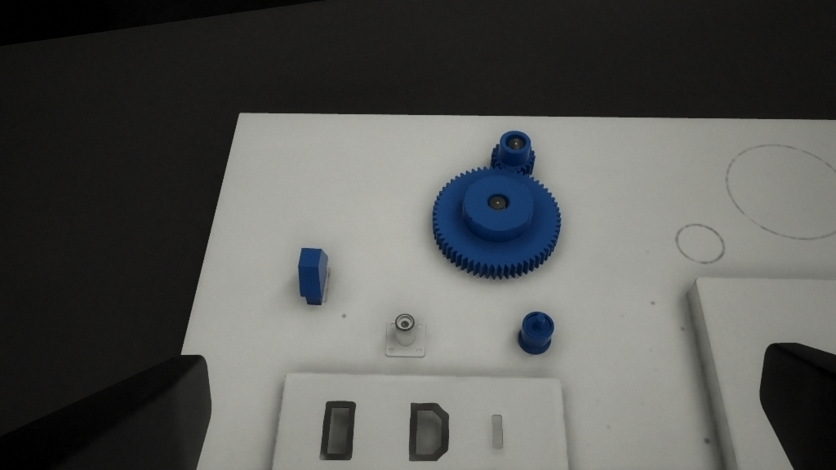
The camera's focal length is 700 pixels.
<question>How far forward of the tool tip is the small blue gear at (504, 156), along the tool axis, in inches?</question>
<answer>roughly 10.0 inches</answer>
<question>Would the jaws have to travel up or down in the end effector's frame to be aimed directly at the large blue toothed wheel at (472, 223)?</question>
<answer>down</answer>
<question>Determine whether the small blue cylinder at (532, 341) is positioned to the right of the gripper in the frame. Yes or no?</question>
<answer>yes</answer>
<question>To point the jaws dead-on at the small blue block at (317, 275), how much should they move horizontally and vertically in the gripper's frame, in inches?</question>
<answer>2.1 inches to the left, 2.1 inches down</answer>
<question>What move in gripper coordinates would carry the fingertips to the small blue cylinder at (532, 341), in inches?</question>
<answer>1.6 inches to the right, 3.1 inches down, 7.0 inches forward</answer>
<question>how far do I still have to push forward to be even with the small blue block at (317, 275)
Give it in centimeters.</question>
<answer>roughly 19.5 centimeters</answer>
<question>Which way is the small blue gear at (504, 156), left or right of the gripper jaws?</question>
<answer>right</answer>
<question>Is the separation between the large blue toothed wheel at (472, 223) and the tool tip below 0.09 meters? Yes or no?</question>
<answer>no</answer>
